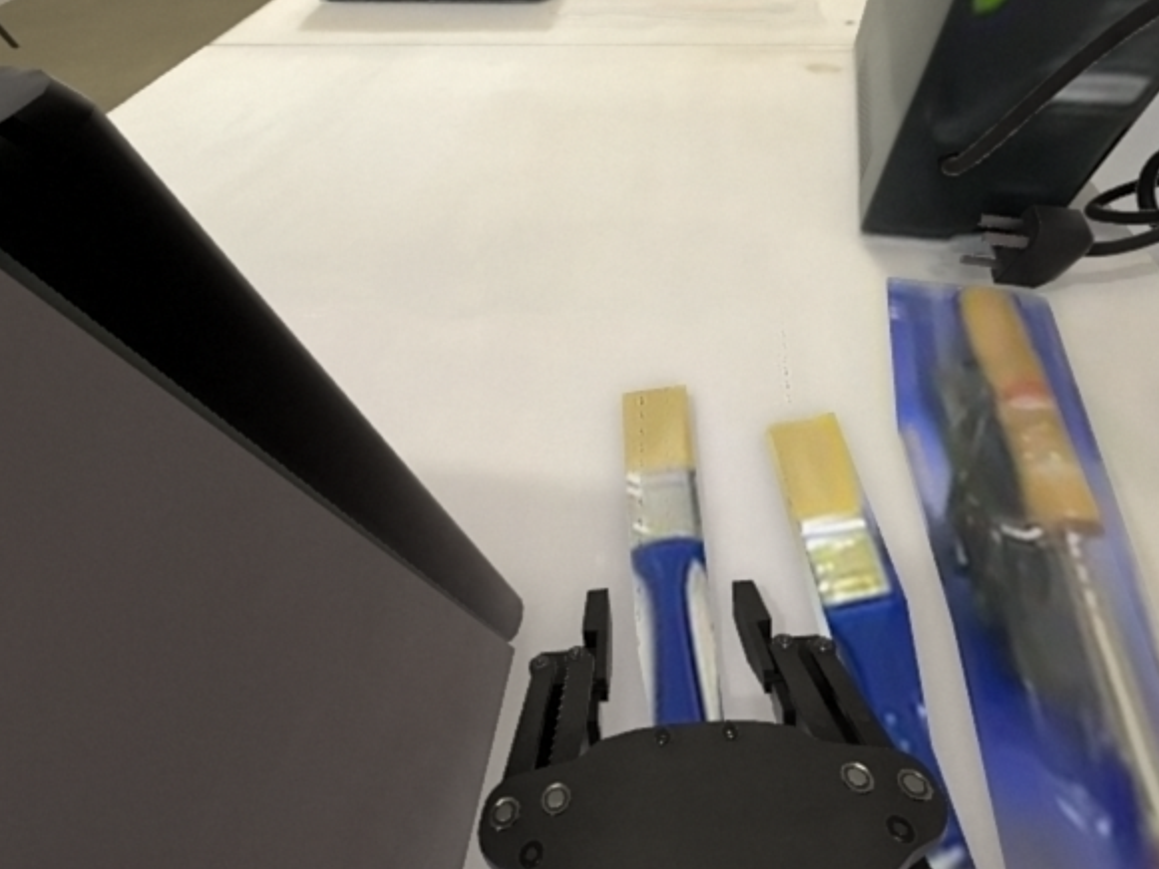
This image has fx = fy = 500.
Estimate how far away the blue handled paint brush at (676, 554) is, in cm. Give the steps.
Physical size ~ 2.7 cm
Edge pixels: (630, 560), (703, 552)
Apparent size = sqrt((703 - 630)**2 + (560 - 552)**2) = 73 px
Distance from the camera = focal length * physical size / apparent size = 500 * 2.7 / 73 = 18.5 cm
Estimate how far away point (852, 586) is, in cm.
17.1
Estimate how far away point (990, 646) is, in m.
0.164
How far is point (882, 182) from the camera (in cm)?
26.0
